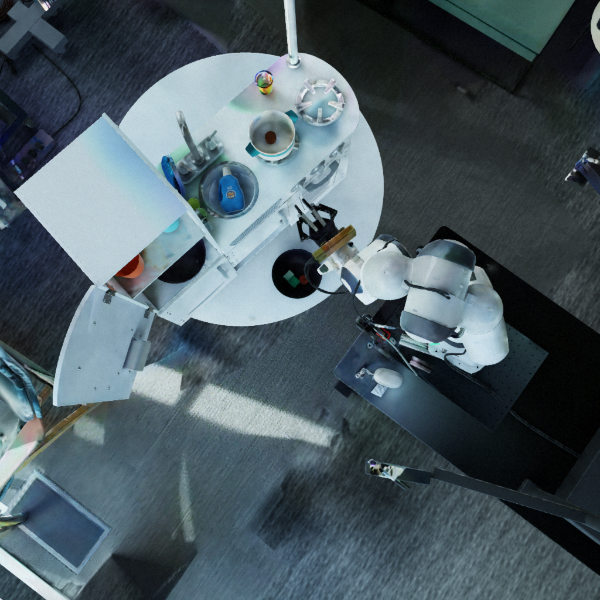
Determine whether the small cup at pixel (266, 84) is located at a distance greater than 4 m from the camera.
a) No
b) Yes
-> a)
depth of the spot at (84, 255)
a) 0.2 m
b) 0.4 m
c) 1.2 m
d) 0.7 m
-> c)
What's the camera's distance to the spot at (42, 149)?
a) 16.8 m
b) 9.3 m
c) 5.2 m
d) 2.9 m
-> d)
what is the distance from camera to the spot at (233, 118) minus the distance to the spot at (381, 269)
a) 0.3 m
b) 0.4 m
-> b)
Which is closest to the camera between the white pot at pixel (273, 118) and the spot at (78, 549)?
a) the spot at (78, 549)
b) the white pot at pixel (273, 118)
-> b)
Estimate the distance between the camera and the white mouse at pixel (391, 381).
a) 1.1 m
b) 1.8 m
-> b)
dist the white mouse at pixel (391, 381) to the white pot at pixel (273, 118)?
a) 1.5 m
b) 0.8 m
-> b)
